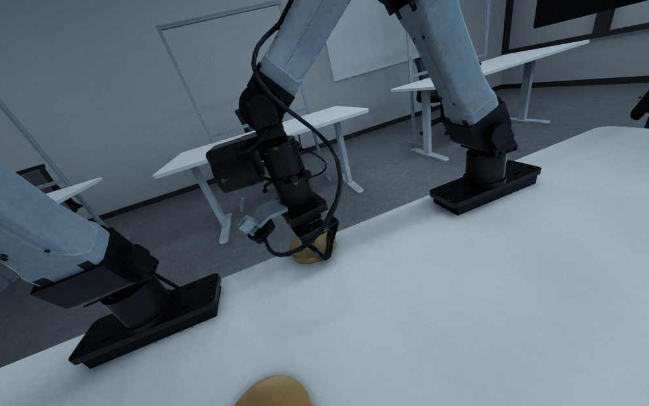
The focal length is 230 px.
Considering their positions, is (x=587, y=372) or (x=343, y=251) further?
(x=343, y=251)

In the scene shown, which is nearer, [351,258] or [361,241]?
[351,258]

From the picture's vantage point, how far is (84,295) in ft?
0.866

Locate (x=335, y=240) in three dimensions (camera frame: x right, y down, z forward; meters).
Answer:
(0.021, 0.071, 0.430)

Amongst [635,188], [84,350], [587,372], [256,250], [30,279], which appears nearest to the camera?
[587,372]

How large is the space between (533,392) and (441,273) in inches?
5.55

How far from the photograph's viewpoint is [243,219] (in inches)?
13.64

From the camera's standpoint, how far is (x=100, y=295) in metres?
0.276

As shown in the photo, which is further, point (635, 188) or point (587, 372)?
point (635, 188)

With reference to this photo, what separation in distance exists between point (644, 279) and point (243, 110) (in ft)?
1.630

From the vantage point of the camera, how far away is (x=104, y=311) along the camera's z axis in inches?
61.36

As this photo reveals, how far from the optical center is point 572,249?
305 millimetres

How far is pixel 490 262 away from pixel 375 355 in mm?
204

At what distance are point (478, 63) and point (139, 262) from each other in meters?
0.533

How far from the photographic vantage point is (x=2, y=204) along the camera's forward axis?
0.188m

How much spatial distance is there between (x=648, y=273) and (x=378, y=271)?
296 mm

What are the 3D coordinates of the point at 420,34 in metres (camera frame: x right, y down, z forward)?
(0.130, -0.226, 0.309)

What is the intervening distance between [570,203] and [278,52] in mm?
504

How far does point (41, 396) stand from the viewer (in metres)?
0.307

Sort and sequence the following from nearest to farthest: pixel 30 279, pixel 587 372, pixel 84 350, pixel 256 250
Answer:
pixel 587 372 → pixel 30 279 → pixel 84 350 → pixel 256 250

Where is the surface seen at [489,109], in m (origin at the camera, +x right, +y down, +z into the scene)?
(0.252, -0.142, 0.350)

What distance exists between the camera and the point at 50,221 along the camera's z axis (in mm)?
222

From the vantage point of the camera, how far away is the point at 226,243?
1933 millimetres
